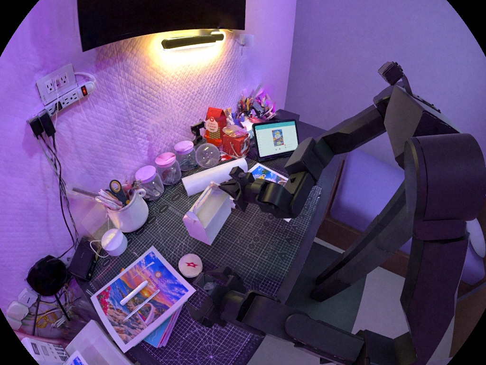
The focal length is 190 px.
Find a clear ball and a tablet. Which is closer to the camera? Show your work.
Clear ball: pixel (211, 155), depth ≈ 83.5 cm
Tablet: pixel (269, 140), depth ≈ 93.8 cm
Depths: 83.5 < 93.8
Answer: clear ball
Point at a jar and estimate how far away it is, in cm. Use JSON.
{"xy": [170, 175], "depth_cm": 77.1}
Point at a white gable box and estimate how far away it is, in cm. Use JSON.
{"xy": [212, 211], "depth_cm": 54.3}
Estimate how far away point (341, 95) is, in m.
1.486
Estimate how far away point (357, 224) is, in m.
1.145
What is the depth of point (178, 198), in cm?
75.2
